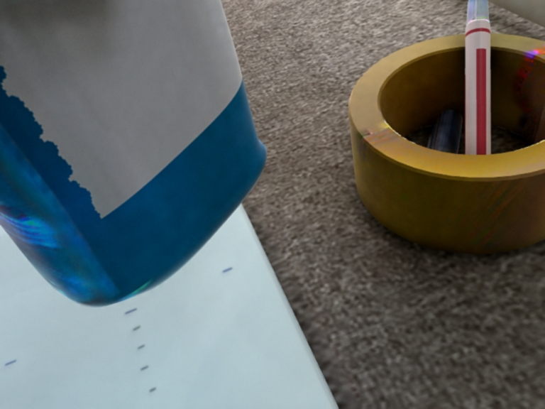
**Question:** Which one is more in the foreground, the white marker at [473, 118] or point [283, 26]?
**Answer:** The white marker at [473, 118]

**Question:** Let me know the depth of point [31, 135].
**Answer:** About 9.3 cm

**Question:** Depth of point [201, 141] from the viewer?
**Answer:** About 12.8 cm

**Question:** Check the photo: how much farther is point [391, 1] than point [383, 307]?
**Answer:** About 17.9 cm

